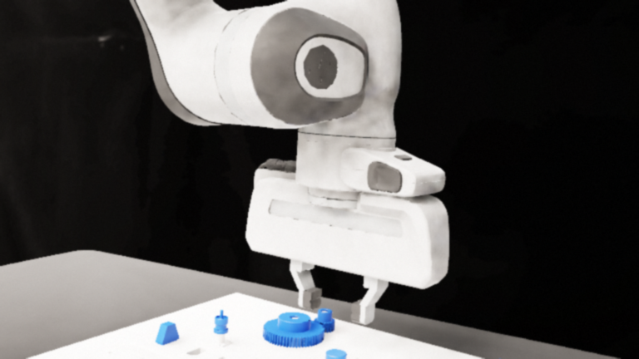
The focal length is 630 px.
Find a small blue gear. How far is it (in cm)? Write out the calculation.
Position in the image: (327, 325)
Endpoints: (321, 309), (328, 332)
Size in the image = sqrt((328 - 321)^2 + (332 - 309)^2) = 24 px
True size ≈ 2.5 cm
Depth = focal length * true size / size in the image = 630 * 2.5 / 24 = 65.6 cm
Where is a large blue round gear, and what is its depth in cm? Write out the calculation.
Position in the image: (283, 332)
Endpoints: (262, 329), (324, 329)
Size in the image = 324 - 262 = 62 px
True size ≈ 6.2 cm
Depth = focal length * true size / size in the image = 630 * 6.2 / 62 = 63.0 cm
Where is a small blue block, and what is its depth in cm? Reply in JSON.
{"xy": [164, 336], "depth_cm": 57.9}
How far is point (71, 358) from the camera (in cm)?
55.8
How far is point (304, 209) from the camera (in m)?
0.584
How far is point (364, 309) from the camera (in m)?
0.560
